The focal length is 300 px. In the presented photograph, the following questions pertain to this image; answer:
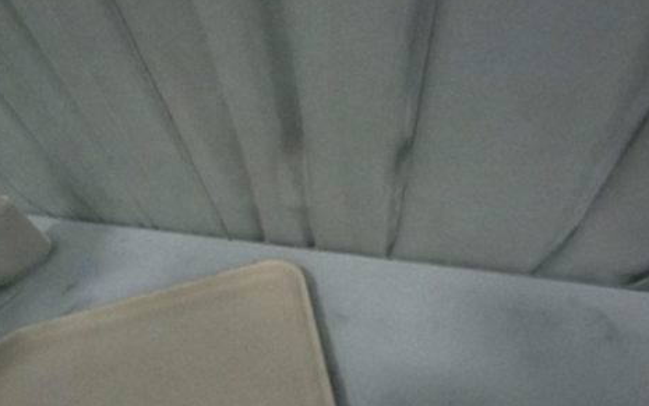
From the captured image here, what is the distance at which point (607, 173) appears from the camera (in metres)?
0.194

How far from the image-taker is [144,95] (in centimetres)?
23.5

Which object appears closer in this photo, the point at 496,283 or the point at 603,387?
the point at 603,387

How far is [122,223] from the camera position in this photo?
0.377 metres

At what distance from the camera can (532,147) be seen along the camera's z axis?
18.2 centimetres

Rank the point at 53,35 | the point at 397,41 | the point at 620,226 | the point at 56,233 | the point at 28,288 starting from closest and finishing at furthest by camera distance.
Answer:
the point at 397,41 < the point at 620,226 < the point at 53,35 < the point at 28,288 < the point at 56,233

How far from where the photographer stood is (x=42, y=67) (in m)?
0.250

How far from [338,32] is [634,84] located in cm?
13.9

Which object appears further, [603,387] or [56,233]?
[56,233]

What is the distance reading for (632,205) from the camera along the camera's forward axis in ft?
0.613

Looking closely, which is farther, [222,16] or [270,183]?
[270,183]

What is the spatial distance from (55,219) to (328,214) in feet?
1.629

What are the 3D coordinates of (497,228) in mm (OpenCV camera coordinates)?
(112, 19, 217)

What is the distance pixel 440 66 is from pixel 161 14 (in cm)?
17.9

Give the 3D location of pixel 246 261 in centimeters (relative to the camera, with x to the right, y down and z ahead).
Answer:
(-8.3, 6.1, 28.7)

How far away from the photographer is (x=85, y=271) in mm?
313

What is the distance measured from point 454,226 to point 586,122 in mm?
89

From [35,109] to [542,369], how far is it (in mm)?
496

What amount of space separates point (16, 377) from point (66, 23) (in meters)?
0.298

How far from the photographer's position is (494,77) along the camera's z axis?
16.7 centimetres

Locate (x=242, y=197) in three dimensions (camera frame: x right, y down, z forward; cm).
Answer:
(-8.2, -0.4, 27.4)

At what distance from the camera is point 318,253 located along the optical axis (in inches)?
11.09

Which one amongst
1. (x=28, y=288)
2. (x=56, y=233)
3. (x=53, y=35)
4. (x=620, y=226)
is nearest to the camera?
(x=620, y=226)
